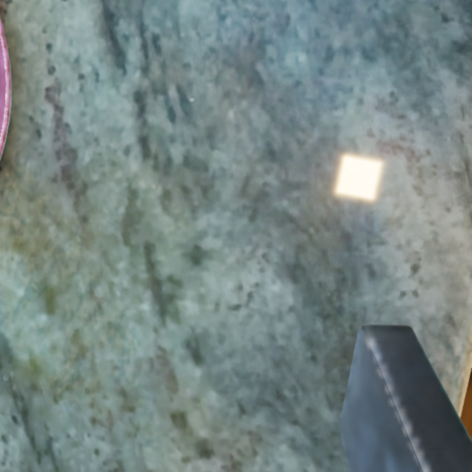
**Question:** Does point (x=14, y=148) lie on the left-hand or right-hand side of the gripper?
**Answer:** left

**Question:** Camera view: point (x=260, y=394) left or right of the gripper?
**Answer:** right

**Question:** Give me the side offset to point (x=178, y=285), measured from the fingertips. Use cm. Roughly is fine. Positive means left.
**Answer:** -1

**Question:** Determine the axial distance between the fingertips and point (x=260, y=394). Use cm. Roughly is fine.
**Answer:** 15

